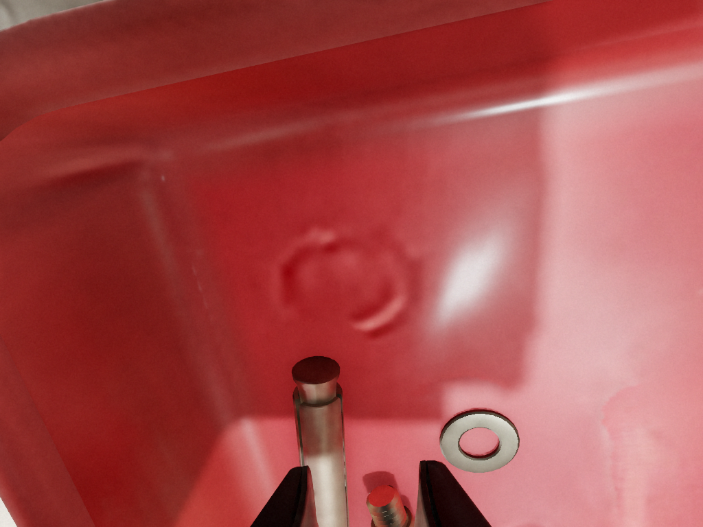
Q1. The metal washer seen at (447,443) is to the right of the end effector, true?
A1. Yes.

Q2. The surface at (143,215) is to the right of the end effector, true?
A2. No.

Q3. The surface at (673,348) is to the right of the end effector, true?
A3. Yes.

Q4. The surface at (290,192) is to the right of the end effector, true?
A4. No.

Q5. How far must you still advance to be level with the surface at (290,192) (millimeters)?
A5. About 24 mm.

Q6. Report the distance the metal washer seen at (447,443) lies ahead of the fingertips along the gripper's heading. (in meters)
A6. About 0.021 m.

